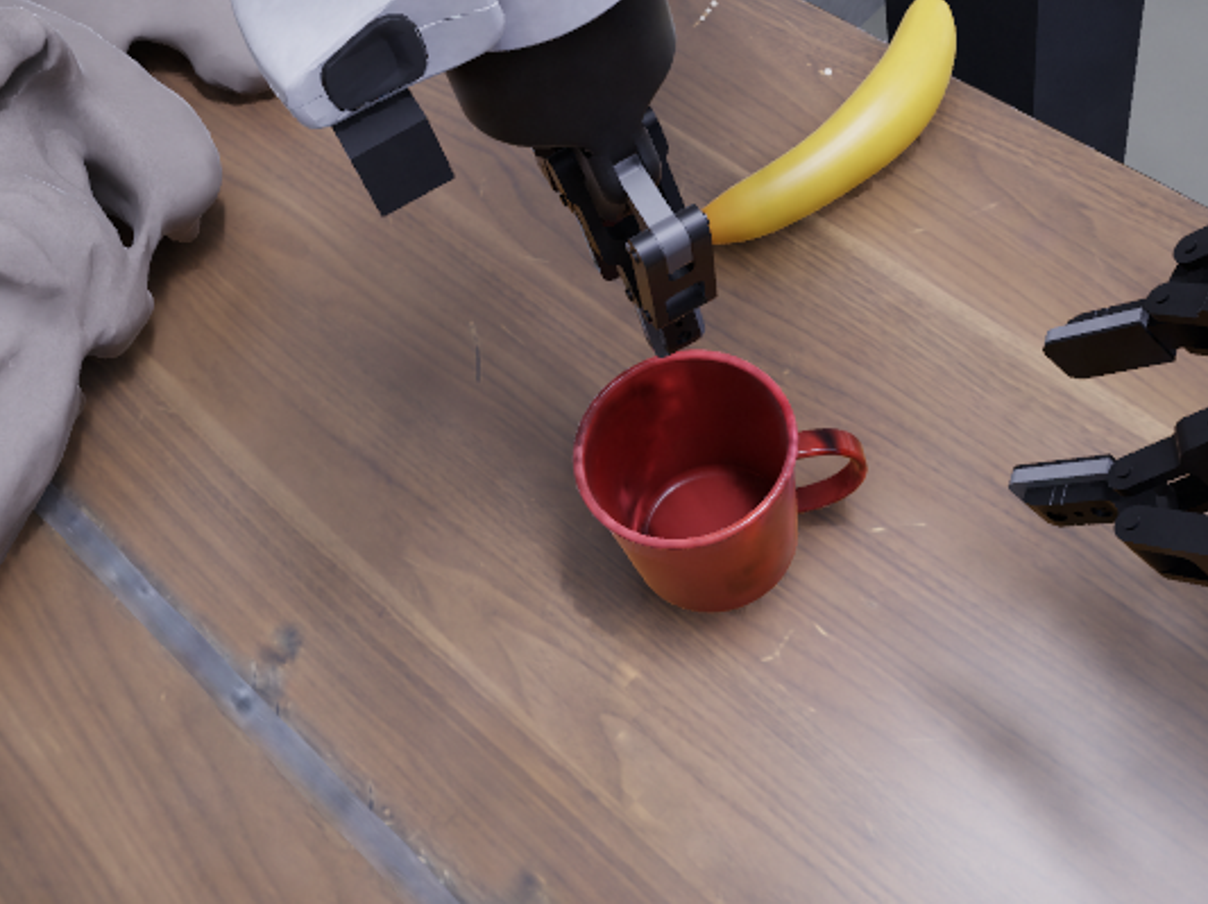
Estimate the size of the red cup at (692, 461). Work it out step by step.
True size ≈ 10.8 cm
Opposite edges: (605, 387), (795, 548)
Size in the image = sqrt((795 - 605)^2 + (548 - 387)^2) = 249 px
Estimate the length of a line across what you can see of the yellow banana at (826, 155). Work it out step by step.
True size ≈ 15.0 cm
Opposite edges: (740, 242), (953, 31)
Size in the image = sqrt((953 - 740)^2 + (242 - 31)^2) = 300 px
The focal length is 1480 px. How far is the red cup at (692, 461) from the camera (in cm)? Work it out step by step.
Distance from the camera = focal length * true size / size in the image = 1480 * 10.8 / 249 = 64.2 cm
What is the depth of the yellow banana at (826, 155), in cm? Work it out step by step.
Distance from the camera = focal length * true size / size in the image = 1480 * 15.0 / 300 = 74.0 cm
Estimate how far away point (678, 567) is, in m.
0.601
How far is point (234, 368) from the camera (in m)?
0.788
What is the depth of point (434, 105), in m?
0.848
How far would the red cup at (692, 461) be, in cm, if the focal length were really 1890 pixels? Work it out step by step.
Distance from the camera = focal length * true size / size in the image = 1890 * 10.8 / 249 = 82.0 cm
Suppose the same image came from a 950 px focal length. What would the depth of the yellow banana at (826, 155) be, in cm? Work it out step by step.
Distance from the camera = focal length * true size / size in the image = 950 * 15.0 / 300 = 47.5 cm
